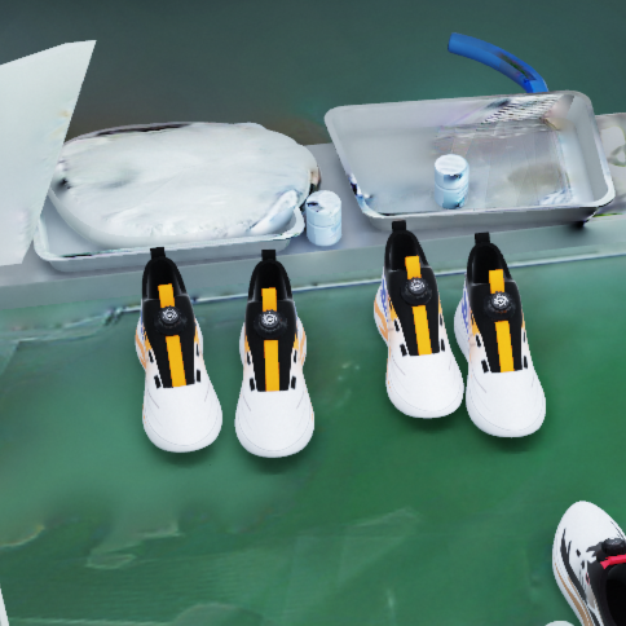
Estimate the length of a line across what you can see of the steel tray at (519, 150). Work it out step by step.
Real size ~ 37.1 cm
Opposite edges: (344, 171), (605, 153)
Size in pixels = sqrt((605 - 344)**2 + (171 - 153)**2) = 262 px
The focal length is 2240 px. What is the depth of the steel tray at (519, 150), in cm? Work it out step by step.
Distance from the camera = focal length * real size / size in pixels = 2240 * 37.1 / 262 = 317.2 cm
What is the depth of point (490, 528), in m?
2.76
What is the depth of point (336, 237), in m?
3.07
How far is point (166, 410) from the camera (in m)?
2.83
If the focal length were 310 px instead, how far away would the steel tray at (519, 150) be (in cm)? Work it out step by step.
Distance from the camera = focal length * real size / size in pixels = 310 * 37.1 / 262 = 43.9 cm
